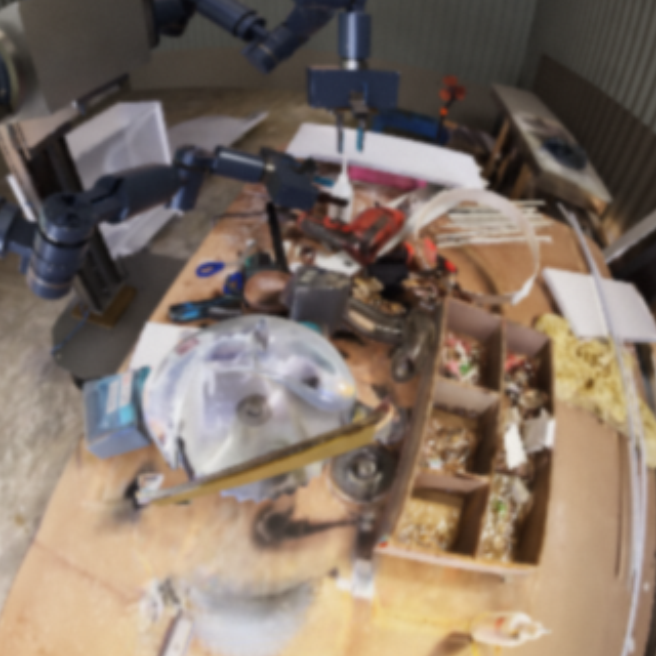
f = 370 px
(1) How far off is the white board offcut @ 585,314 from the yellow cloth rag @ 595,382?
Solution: distance from the yellow cloth rag @ 595,382 to the white board offcut @ 585,314 is roughly 0.165 m
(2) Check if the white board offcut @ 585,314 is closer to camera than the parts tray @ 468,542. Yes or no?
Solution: No
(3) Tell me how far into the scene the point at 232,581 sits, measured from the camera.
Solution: The point at 232,581 has a depth from the camera of 0.364 m.
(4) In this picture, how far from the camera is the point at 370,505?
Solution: As far as I can tell, the point at 370,505 is 0.446 m from the camera.
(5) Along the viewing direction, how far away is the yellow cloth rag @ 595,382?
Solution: As far as I can tell, the yellow cloth rag @ 595,382 is 0.590 m from the camera.
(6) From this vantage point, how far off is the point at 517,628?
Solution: As far as I can tell, the point at 517,628 is 0.278 m from the camera.
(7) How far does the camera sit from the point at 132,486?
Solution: The camera's distance to the point at 132,486 comes out to 0.414 m.
